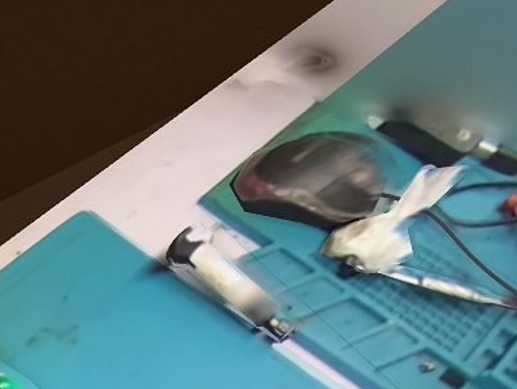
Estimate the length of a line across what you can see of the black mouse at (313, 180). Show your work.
True span: about 9.8 cm
Endpoints: (243, 166), (381, 194)
Span in the image = sqrt((381 - 243)^2 + (194 - 166)^2) = 141 px
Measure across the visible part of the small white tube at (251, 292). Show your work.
True span: about 9.5 cm
Endpoints: (176, 236), (294, 325)
Span in the image = sqrt((294 - 176)^2 + (325 - 236)^2) = 148 px
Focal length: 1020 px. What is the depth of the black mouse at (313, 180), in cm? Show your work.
Distance from the camera = focal length * true span / span in the image = 1020 * 9.8 / 141 = 70.9 cm
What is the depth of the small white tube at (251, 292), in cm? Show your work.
Distance from the camera = focal length * true span / span in the image = 1020 * 9.5 / 148 = 65.5 cm
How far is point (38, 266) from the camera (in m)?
0.661
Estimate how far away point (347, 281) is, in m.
0.686
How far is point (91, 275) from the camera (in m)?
0.662
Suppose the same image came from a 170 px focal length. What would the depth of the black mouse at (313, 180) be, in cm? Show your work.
Distance from the camera = focal length * true span / span in the image = 170 * 9.8 / 141 = 11.8 cm
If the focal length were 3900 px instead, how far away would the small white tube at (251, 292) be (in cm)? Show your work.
Distance from the camera = focal length * true span / span in the image = 3900 * 9.5 / 148 = 250.3 cm
